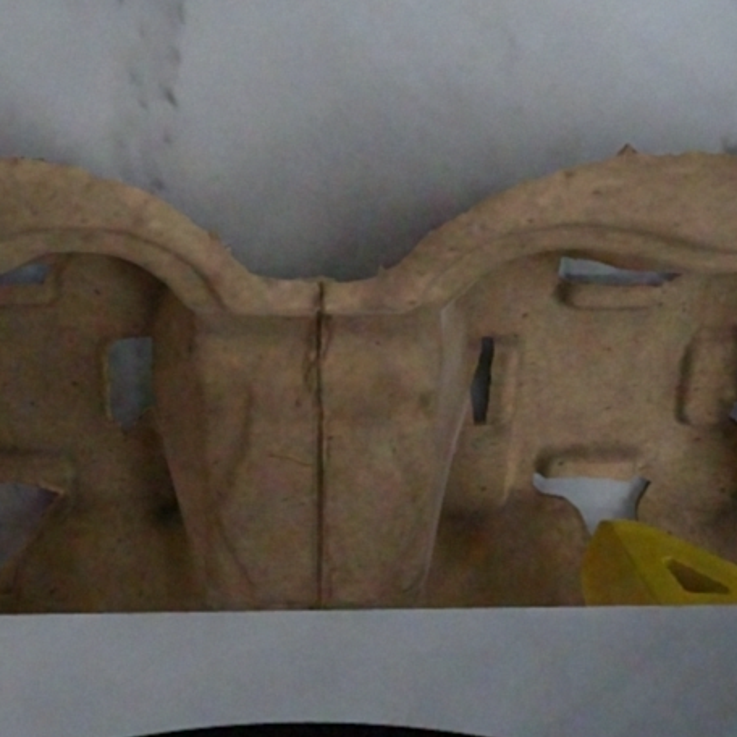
sensor-to-spot at <484, 430> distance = 17.6cm.
sensor-to-spot at <721, 155> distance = 11.3cm.
sensor-to-spot at <713, 328> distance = 17.0cm.
sensor-to-spot at <75, 220> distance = 10.7cm.
